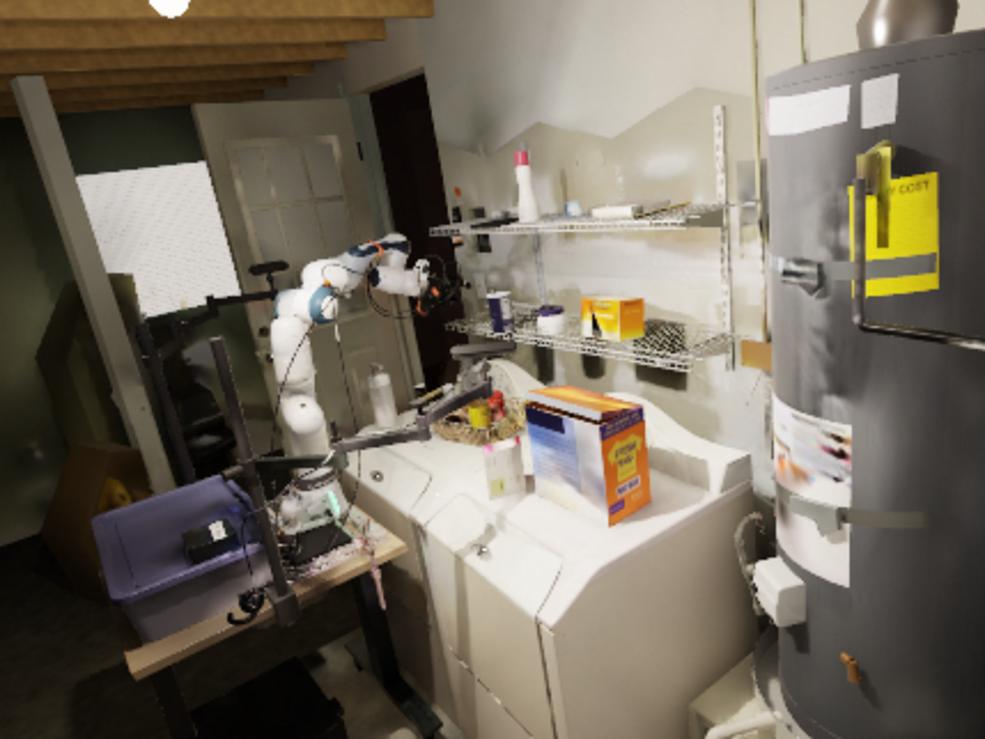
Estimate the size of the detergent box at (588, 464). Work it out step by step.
Real span ~ 32.9 cm
Edge pixels: (582, 390), (593, 520)
Span in the image = sqrt((593 - 582)**2 + (520 - 390)**2) = 130 px
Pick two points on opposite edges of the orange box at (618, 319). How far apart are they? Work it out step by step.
Real span ~ 20.2 cm
Edge pixels: (580, 319), (644, 319)
Span in the image = 644 - 580 = 64 px
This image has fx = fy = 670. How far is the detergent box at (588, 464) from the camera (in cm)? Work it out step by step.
Distance = focal length * real span / span in the image = 670 * 32.9 / 130 = 169.6 cm
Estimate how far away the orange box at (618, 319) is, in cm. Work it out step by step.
Distance = focal length * real span / span in the image = 670 * 20.2 / 64 = 211.5 cm
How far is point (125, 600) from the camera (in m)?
1.605
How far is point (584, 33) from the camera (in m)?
2.136
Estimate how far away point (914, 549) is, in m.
1.273
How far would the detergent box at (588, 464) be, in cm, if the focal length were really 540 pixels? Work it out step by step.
Distance = focal length * real span / span in the image = 540 * 32.9 / 130 = 136.7 cm
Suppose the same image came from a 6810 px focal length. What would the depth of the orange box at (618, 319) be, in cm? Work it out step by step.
Distance = focal length * real span / span in the image = 6810 * 20.2 / 64 = 2149.4 cm
